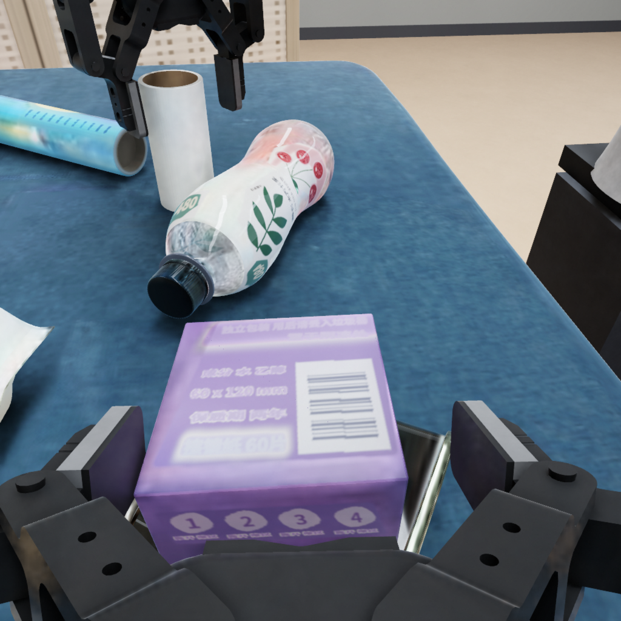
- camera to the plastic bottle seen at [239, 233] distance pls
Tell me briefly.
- It's about 12 in away.
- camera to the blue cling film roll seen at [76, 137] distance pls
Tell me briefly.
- It's about 18 in away.
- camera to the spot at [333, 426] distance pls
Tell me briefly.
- It's about 6 in away.
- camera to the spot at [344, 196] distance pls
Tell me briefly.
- It's about 18 in away.
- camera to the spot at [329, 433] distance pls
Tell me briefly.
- It's about 6 in away.
